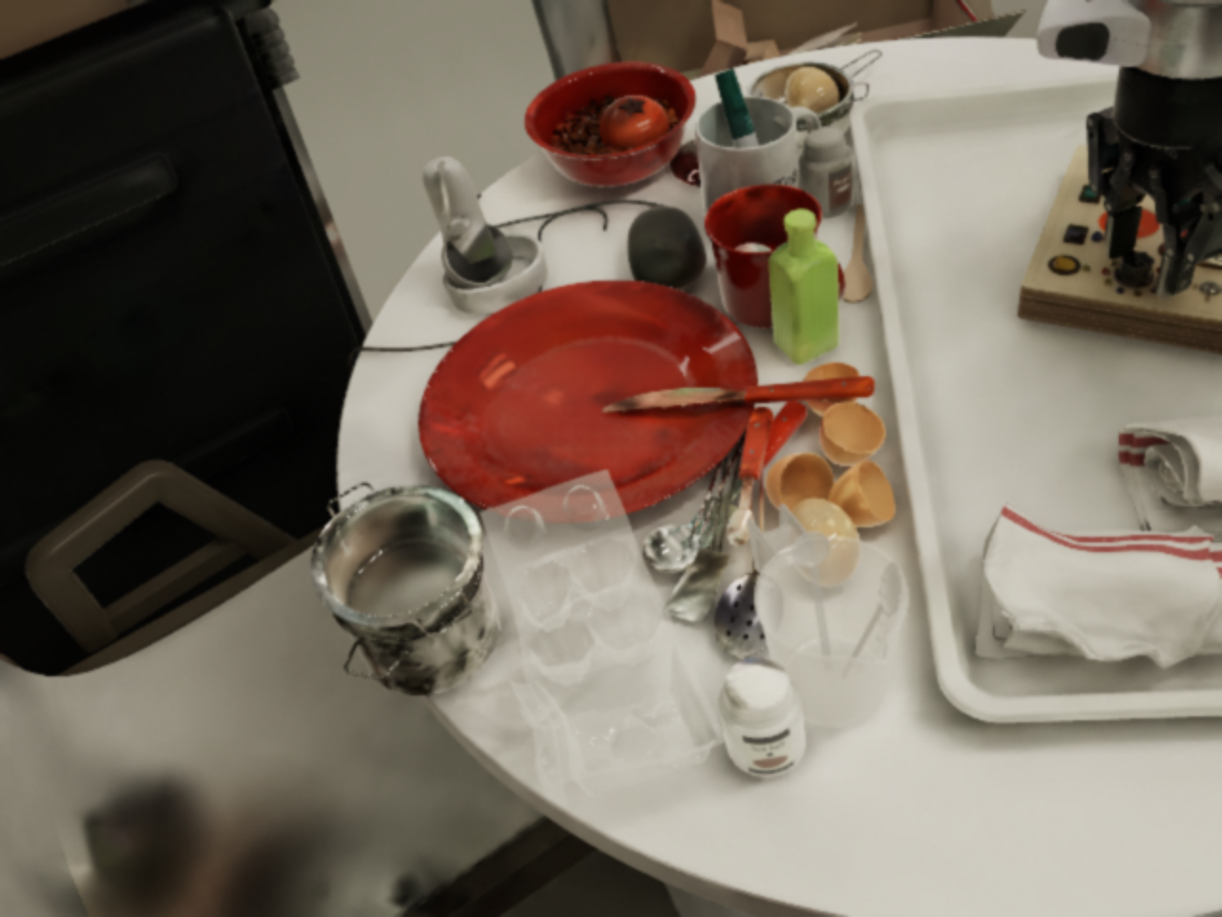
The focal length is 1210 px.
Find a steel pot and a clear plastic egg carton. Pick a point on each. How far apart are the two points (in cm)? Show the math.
Steel pot: pixel (442, 671), depth ≈ 75.4 cm
Clear plastic egg carton: pixel (653, 709), depth ≈ 71.7 cm
Offset in the image plane ≈ 13.2 cm
Depth offset = 75.4 - 71.7 = 3.7 cm
Straight-line distance = √(offset in the image plane² + depth offset²) = √(13.2² + 3.7²) = 13.7 cm
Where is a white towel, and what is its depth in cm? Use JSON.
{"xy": [1175, 581], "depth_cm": 66.4}
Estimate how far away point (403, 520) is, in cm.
77.9
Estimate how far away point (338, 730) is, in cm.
108.9
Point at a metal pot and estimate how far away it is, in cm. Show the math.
Location: (422, 545)
Edges: (311, 556), (476, 566)
Apparent span = √((476 - 311)² + (566 - 556)²) = 165 px
Real span ≈ 10.4 cm
Depth = focal length × real span / apparent span = 1210 × 10.4 / 165 = 76.3 cm
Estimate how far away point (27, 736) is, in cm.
107.6
